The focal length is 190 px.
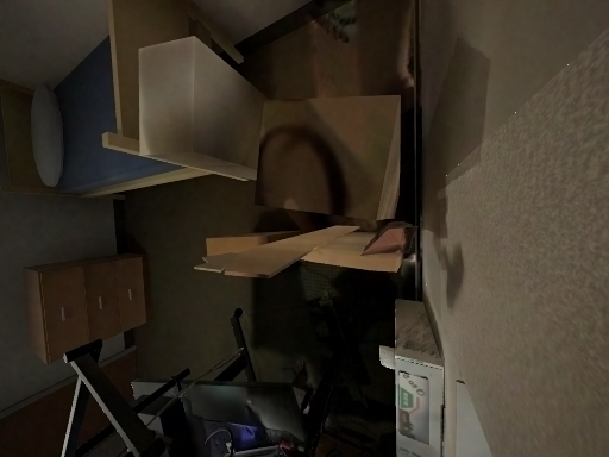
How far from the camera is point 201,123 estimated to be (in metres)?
0.56

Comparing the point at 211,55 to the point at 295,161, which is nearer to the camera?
the point at 295,161

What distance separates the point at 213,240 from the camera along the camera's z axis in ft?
3.84

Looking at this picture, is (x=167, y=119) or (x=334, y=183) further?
(x=167, y=119)

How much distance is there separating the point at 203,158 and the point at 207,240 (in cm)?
70.5

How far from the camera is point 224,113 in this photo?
2.058 ft

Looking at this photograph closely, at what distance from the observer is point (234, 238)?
3.589ft

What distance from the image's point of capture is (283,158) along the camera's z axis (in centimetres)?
25.5

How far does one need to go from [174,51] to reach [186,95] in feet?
0.41

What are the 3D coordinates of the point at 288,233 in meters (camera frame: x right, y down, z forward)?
(-0.100, 0.033, 1.183)

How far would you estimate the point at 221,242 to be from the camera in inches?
44.91

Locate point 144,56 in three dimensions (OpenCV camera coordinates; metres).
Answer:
(-0.470, -0.505, 0.557)

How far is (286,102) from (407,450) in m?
0.97

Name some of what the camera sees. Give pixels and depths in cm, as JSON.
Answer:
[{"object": "pinkish package", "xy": [391, 237], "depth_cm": 43.9}, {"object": "tall carton", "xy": [337, 177], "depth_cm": 23.6}]

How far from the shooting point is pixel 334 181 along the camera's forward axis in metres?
0.24

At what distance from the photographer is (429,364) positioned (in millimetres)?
542

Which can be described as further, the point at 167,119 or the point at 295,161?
the point at 167,119

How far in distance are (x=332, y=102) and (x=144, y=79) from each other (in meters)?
0.68
